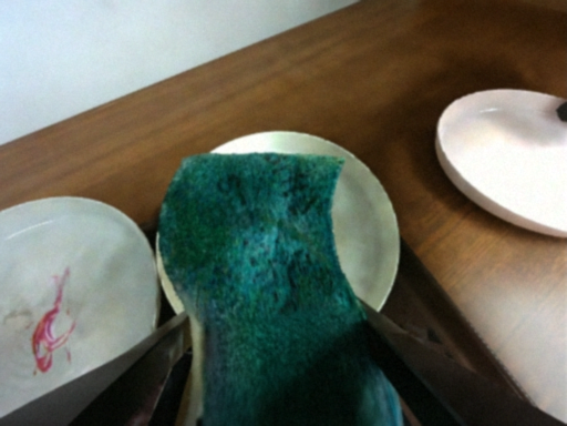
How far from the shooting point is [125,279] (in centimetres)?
17.8

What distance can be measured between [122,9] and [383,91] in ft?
1.130

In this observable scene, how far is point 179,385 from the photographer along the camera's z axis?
7.3 cm

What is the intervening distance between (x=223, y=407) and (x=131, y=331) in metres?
0.143

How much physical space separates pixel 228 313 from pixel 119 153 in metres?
0.292

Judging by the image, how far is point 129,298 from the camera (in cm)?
17.3

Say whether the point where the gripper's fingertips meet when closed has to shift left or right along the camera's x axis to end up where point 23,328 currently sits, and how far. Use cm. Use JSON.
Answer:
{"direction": "left", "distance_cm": 18.5}

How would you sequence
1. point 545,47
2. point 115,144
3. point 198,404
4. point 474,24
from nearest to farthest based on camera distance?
point 198,404 → point 115,144 → point 545,47 → point 474,24

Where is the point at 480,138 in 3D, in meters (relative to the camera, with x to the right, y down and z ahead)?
(0.217, -0.082, 0.250)

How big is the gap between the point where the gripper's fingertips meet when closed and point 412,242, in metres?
0.157

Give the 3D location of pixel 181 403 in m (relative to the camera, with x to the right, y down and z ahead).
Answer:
(-0.031, 0.058, 0.070)

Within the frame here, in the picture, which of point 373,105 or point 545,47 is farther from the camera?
point 545,47

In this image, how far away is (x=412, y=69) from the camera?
0.332 meters

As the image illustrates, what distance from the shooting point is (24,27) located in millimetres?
243

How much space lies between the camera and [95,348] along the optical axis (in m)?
0.159

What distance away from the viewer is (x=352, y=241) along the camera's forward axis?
190 mm

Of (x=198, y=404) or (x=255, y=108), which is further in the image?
(x=255, y=108)

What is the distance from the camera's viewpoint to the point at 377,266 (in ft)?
0.582

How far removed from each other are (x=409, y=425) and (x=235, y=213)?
3.24 inches

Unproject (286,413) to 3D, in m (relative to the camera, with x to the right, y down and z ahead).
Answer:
(0.001, 0.053, 0.061)

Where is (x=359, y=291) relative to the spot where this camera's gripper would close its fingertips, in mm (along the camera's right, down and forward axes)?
(61, 18, 80)

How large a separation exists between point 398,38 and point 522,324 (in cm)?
43.1

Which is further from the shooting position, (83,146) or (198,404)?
(83,146)

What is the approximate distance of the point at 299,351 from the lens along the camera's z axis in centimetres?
6.6

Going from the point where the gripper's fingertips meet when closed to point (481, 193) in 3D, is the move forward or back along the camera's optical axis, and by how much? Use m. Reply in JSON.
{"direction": "forward", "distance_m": 0.099}

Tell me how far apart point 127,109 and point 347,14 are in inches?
16.92

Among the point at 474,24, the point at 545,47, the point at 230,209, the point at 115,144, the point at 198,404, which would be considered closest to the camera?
the point at 198,404
